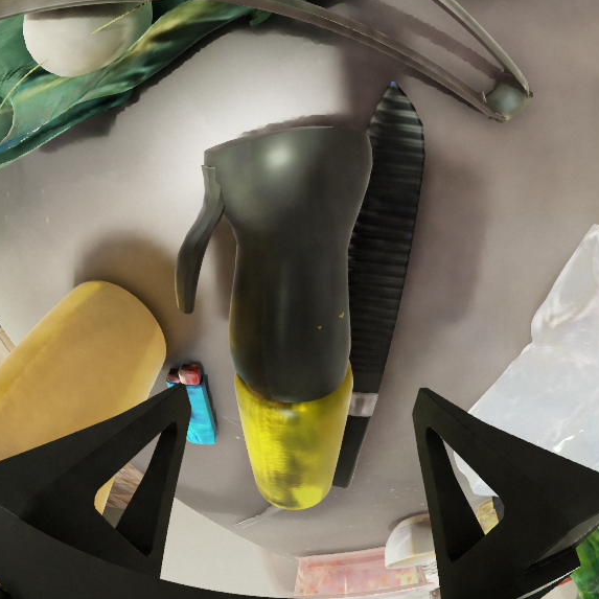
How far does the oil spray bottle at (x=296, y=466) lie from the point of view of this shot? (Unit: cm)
Close to 15 cm.

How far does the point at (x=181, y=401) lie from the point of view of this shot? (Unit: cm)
Close to 10 cm.

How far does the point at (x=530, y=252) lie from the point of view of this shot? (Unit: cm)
Close to 14 cm.

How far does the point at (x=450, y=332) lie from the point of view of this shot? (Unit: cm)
Close to 17 cm.

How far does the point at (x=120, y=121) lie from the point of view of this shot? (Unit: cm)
Close to 11 cm.

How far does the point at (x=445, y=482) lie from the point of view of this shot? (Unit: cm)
Close to 8 cm.

